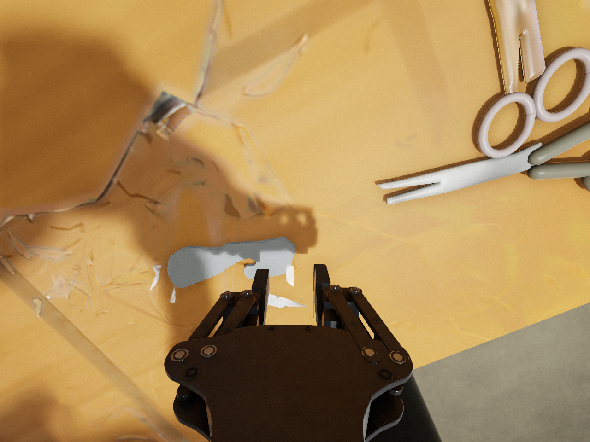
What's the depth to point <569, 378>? 1313mm
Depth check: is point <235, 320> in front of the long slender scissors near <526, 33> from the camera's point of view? Yep
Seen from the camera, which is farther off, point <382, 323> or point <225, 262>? Point <225, 262>
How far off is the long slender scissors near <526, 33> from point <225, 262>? 216mm
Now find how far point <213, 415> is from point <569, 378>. 1859mm
